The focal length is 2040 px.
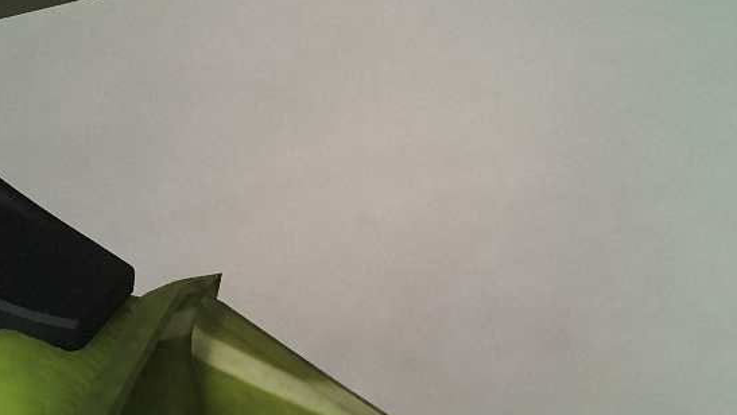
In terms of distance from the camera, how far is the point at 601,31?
39.54 inches

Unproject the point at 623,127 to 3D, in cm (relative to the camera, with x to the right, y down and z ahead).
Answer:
(11.8, -3.7, 94.4)

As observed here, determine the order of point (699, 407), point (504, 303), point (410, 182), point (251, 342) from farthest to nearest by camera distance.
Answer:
point (410, 182), point (504, 303), point (699, 407), point (251, 342)

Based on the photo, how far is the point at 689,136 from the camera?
92.3cm

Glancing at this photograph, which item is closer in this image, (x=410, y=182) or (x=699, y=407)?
(x=699, y=407)

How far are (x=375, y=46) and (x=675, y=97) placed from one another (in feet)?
0.605

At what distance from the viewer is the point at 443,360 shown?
34.22 inches

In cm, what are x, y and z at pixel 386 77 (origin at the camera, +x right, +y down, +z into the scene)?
(0.9, -6.6, 103.9)

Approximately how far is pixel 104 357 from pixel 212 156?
27.74 inches

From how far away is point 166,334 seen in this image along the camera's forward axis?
363 millimetres

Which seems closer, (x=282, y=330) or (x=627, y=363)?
(x=627, y=363)

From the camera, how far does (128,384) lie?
13.02 inches

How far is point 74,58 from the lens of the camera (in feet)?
3.800

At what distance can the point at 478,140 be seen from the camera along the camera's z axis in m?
0.974

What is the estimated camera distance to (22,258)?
1.121 ft

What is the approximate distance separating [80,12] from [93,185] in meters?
0.173

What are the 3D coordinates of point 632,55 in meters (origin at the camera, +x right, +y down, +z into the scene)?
(0.127, -0.073, 0.981)

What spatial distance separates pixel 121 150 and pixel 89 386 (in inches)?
29.47

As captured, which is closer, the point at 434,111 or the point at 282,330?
the point at 282,330

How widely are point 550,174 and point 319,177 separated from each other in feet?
0.402

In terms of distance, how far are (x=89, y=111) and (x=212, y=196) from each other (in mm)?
131

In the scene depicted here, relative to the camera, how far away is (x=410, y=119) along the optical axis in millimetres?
1005

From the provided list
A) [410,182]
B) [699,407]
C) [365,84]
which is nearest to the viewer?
[699,407]
